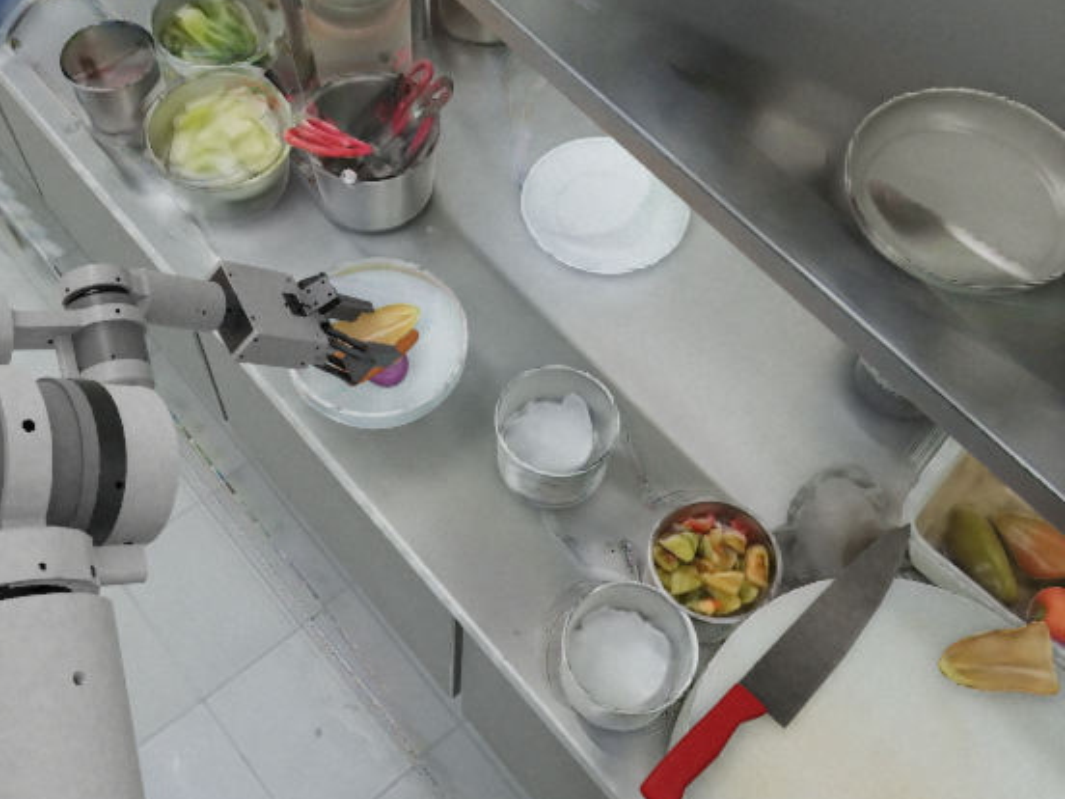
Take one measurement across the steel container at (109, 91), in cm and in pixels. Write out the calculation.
Actual size: about 14.7 cm
Edge pixels: (99, 21), (131, 146)
Size in the image = sqrt((131 - 99)^2 + (146 - 21)^2) = 129 px
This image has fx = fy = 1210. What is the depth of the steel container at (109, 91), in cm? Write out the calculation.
Depth = focal length * actual size / size in the image = 1210 * 14.7 / 129 = 137.9 cm
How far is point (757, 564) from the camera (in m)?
1.136
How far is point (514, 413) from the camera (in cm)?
126.4
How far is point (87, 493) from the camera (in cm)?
56.8
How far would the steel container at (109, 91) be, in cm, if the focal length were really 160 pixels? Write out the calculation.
Depth = focal length * actual size / size in the image = 160 * 14.7 / 129 = 18.2 cm
